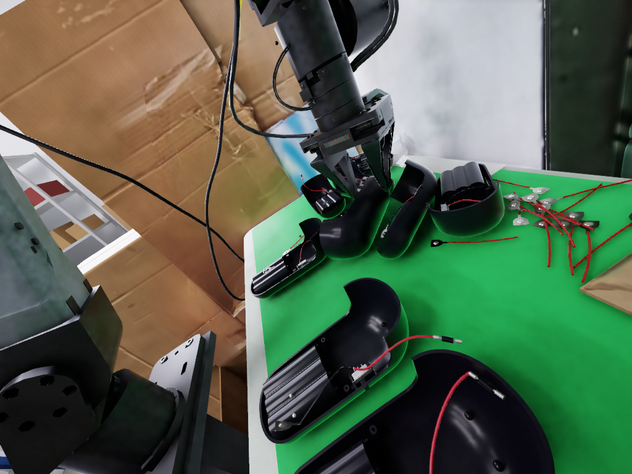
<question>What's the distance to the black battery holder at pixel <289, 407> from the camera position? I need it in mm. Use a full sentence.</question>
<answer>The distance from the camera to the black battery holder at pixel <289, 407> is 161 millimetres.</answer>
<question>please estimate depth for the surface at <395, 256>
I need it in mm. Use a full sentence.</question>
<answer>The surface at <395, 256> is at a depth of 242 millimetres.</answer>
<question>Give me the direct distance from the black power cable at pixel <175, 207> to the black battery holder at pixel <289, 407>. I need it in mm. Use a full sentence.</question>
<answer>The actual distance between the black power cable at pixel <175, 207> and the black battery holder at pixel <289, 407> is close to 306 millimetres.</answer>
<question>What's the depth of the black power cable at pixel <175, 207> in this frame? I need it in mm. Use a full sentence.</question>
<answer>Relative to the camera, the black power cable at pixel <175, 207> sits at a depth of 337 millimetres.</answer>
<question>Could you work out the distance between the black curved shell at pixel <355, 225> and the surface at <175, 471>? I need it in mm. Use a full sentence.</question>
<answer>Measured in 3D, the distance from the black curved shell at pixel <355, 225> to the surface at <175, 471> is 259 millimetres.</answer>
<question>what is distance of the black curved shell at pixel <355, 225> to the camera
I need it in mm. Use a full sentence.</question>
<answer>The depth of the black curved shell at pixel <355, 225> is 260 millimetres.</answer>
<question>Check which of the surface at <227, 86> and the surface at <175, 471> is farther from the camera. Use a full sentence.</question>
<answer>In this photo, of the surface at <227, 86> and the surface at <175, 471>, the more distant one is the surface at <227, 86>.</answer>
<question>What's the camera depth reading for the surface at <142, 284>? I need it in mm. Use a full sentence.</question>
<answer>In this image, the depth of the surface at <142, 284> is roughly 648 millimetres.</answer>
